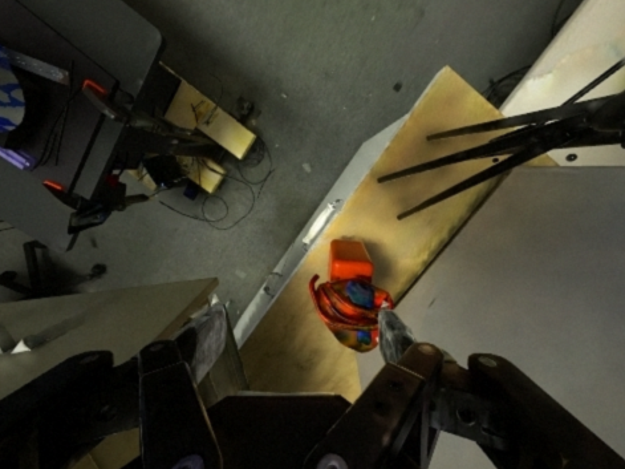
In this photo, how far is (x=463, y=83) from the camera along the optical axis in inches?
11.84

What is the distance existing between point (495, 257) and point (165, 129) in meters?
0.728

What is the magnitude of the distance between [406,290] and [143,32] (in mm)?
720

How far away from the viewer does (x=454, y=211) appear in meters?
0.354

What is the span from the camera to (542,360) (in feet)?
0.533

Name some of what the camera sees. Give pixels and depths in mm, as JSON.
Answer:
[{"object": "counter drawer", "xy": [315, 229], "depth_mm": 459}, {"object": "small black tripod", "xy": [613, 113], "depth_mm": 111}]

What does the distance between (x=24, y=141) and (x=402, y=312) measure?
0.864 metres

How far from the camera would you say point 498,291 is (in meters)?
0.220

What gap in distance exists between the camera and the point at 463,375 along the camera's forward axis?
7.4cm

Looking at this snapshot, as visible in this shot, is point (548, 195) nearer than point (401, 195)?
Yes

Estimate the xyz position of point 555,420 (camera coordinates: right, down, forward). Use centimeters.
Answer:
(5.9, 4.4, 5.1)

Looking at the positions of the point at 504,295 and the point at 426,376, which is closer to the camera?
the point at 426,376

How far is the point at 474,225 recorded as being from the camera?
29.8cm

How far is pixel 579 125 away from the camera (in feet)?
0.420

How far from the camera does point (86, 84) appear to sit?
0.471m

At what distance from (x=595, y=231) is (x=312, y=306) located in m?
0.367

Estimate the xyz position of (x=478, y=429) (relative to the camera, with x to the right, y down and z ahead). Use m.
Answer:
(0.052, 0.060, 0.067)

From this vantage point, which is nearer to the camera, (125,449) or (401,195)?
(125,449)
